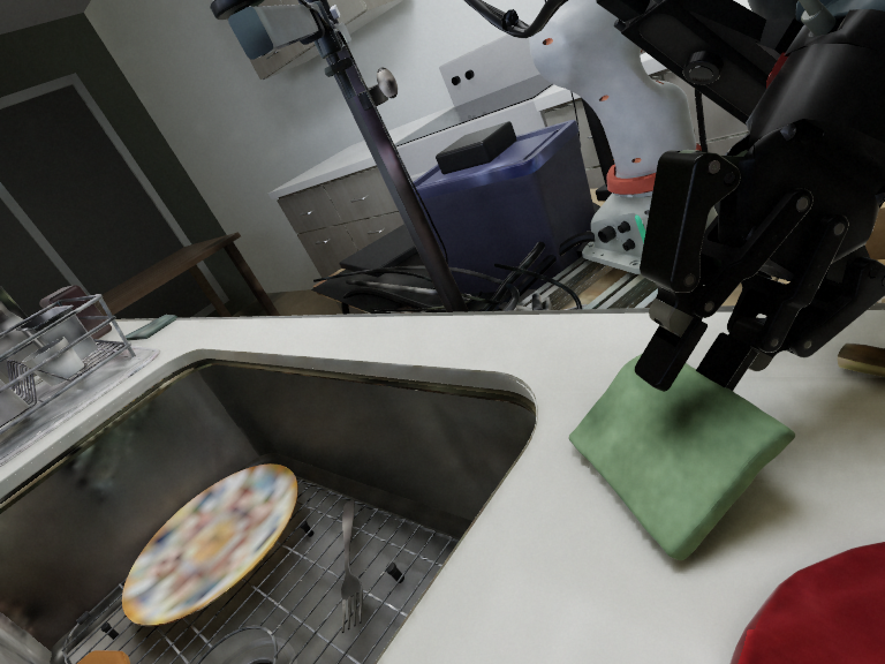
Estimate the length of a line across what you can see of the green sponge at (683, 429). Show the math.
Real span ≈ 7.5 cm
Endpoints: (622, 499), (722, 386)
Span in pixels = √((722 - 622)² + (499 - 386)²) = 151 px
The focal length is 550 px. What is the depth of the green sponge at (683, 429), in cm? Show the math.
Distance from the camera = focal length · real span / span in pixels = 550 · 7.5 / 151 = 27.3 cm
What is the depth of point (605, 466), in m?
0.30
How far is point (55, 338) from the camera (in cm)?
104.3
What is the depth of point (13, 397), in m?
0.91
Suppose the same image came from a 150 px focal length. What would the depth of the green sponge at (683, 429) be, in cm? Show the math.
Distance from the camera = focal length · real span / span in pixels = 150 · 7.5 / 151 = 7.5 cm
